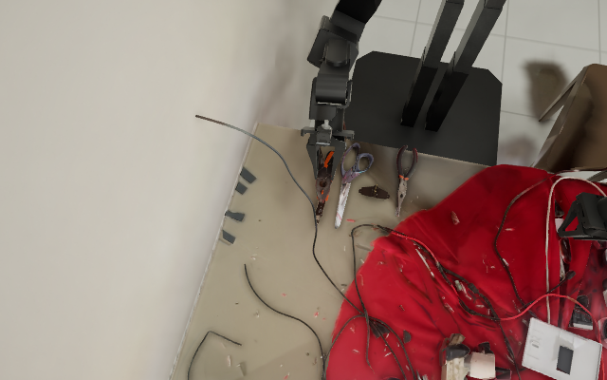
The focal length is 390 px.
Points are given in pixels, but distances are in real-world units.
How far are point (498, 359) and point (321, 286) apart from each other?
35.6cm

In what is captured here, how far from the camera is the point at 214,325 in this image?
781mm

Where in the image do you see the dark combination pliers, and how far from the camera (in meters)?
(323,173), 0.803 meters

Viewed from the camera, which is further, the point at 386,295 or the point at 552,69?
the point at 552,69

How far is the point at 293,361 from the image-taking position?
75.0cm

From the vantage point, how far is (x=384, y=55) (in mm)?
1672

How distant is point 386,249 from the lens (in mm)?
821

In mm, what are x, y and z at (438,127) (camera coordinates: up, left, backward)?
(239, -519, -1498)

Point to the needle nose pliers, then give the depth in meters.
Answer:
(401, 183), 0.862 meters

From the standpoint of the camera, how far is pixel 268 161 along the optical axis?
0.910 metres

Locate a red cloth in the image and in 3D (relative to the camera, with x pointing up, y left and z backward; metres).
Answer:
(431, 321), at (-0.258, -0.250, -0.765)

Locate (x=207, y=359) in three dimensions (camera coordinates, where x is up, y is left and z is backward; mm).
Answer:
(-329, 187, -758)

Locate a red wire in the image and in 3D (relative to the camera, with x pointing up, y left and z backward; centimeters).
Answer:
[467,309], at (-23.3, -32.0, -76.3)

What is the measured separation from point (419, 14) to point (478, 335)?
179.7cm

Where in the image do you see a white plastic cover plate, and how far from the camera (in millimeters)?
[542, 334], 729 millimeters

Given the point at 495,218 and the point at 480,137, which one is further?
the point at 480,137

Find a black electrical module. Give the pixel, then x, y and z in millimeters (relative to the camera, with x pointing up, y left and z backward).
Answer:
(577, 320), at (-246, -516, -736)

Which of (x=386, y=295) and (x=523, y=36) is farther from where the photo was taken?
(x=523, y=36)

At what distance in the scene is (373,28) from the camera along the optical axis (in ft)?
6.686

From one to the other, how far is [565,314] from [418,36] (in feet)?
5.324

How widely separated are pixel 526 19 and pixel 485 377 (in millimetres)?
1970

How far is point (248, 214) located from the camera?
86.4cm

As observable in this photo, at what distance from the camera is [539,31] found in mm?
1983
